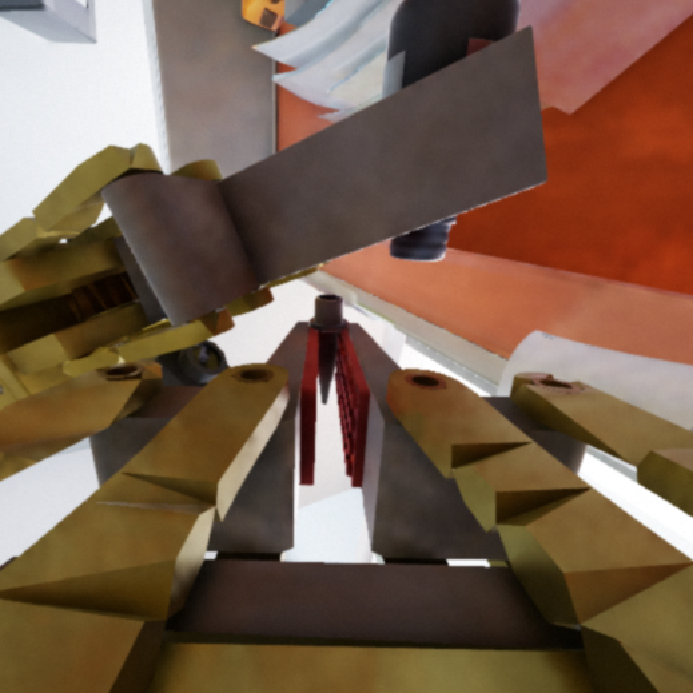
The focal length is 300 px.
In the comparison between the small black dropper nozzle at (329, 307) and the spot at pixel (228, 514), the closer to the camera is the spot at pixel (228, 514).
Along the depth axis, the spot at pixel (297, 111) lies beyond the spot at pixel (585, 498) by 37.5 centimeters.
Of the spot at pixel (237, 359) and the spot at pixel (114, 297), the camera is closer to the spot at pixel (114, 297).
